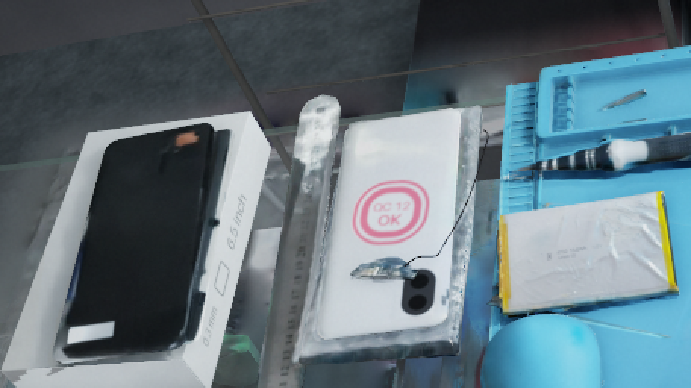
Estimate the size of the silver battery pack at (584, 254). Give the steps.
Actual size ≈ 9.1 cm
Opposite edges: (497, 268), (672, 242)
Size in the image = √((672 - 497)² + (268 - 242)²) = 177 px
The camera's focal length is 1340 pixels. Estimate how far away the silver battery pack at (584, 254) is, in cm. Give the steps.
Depth = focal length × actual size / size in the image = 1340 × 9.1 / 177 = 68.9 cm
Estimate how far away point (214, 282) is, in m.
0.743
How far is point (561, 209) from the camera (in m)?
0.716
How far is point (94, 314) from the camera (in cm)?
72.9
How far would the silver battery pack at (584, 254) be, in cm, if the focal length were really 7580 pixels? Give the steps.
Depth = focal length × actual size / size in the image = 7580 × 9.1 / 177 = 389.7 cm
